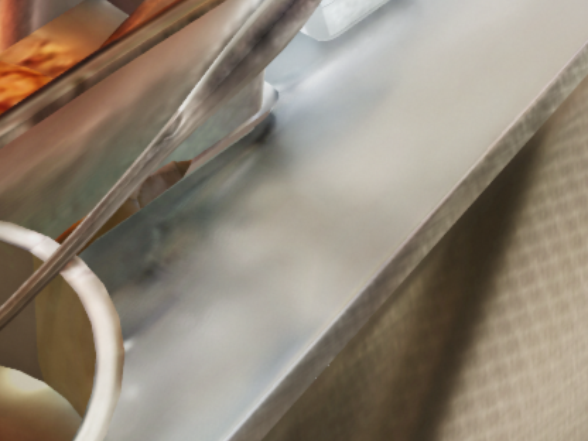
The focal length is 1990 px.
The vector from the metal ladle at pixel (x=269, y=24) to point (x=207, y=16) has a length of 13 centimeters.
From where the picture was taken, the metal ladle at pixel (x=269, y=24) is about 108 centimeters away.
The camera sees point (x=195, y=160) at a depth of 128 centimeters.
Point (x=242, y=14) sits 123 centimeters from the camera.
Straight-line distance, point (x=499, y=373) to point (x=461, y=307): 10 centimeters.
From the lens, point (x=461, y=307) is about 132 centimeters away.
